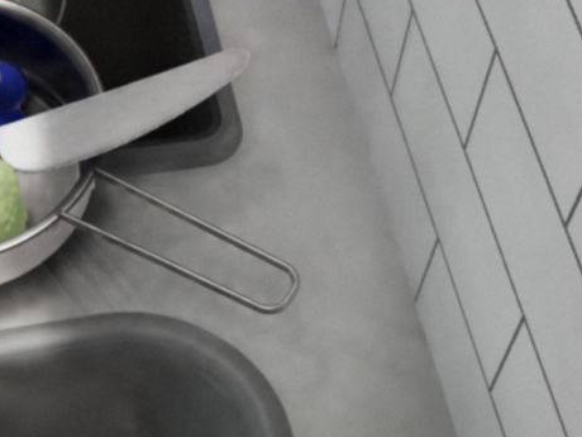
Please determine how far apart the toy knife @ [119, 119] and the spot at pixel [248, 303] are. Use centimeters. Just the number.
7

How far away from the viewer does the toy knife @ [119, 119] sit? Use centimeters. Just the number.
43

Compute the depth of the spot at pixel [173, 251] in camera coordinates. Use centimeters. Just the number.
45

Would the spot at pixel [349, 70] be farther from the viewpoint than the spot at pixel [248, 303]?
Yes.

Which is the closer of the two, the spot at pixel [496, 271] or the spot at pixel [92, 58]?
spot at pixel [496, 271]

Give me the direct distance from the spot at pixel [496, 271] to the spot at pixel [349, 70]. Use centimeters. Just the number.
13

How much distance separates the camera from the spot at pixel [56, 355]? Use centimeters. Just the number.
42

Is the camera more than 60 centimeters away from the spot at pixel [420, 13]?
No.

